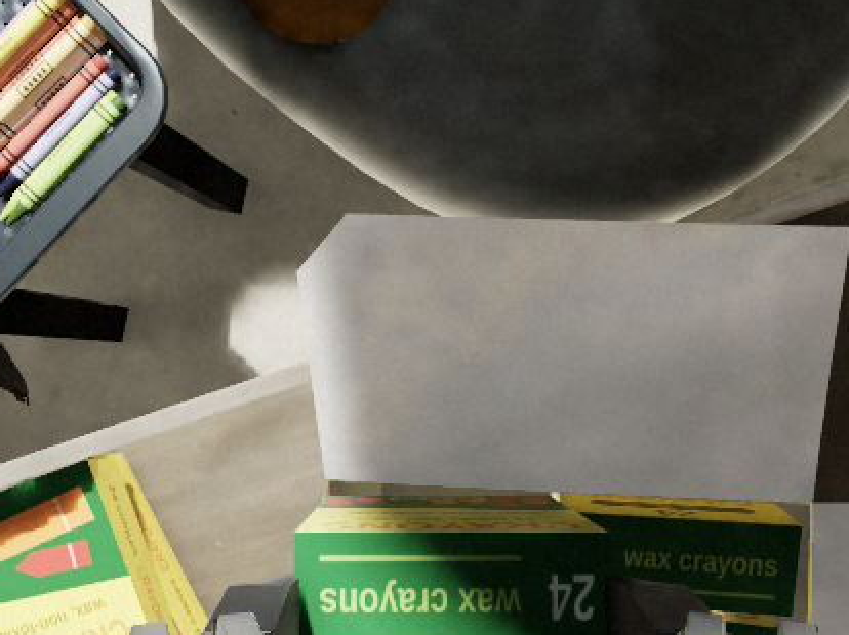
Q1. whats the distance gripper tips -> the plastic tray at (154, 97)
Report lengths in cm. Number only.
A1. 33.2

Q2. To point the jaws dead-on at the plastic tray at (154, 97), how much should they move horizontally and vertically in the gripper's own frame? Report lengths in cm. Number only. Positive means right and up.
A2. -13.0, 15.6

